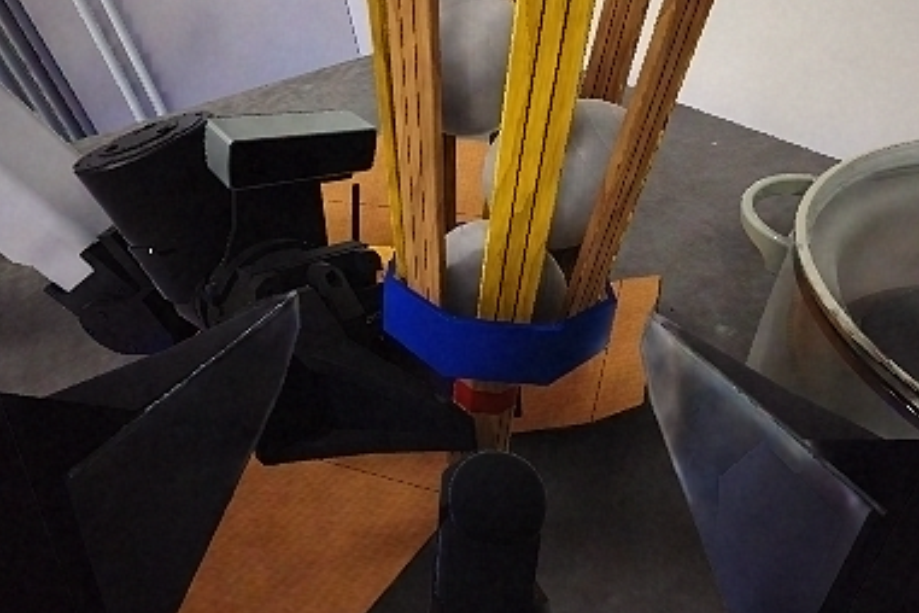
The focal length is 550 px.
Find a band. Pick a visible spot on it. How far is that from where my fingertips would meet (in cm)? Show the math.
Where the fingertips would meet: at (471, 324), depth ≈ 13.6 cm
Band: at (420, 331), depth ≈ 13.3 cm
Forward = object depth − fingertip depth = 13.3 − 13.6 = -0.3 cm
Right of the fingertips ≈ -1.2 cm
Down from the fingertips ≈ 0.2 cm
Total distance = √(forward² + right² + down²) = √((-0.3)² + (-1.2)² + 0.2²) = 1.3 cm
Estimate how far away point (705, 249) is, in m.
0.457
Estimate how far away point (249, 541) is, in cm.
23.2
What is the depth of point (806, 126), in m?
0.558
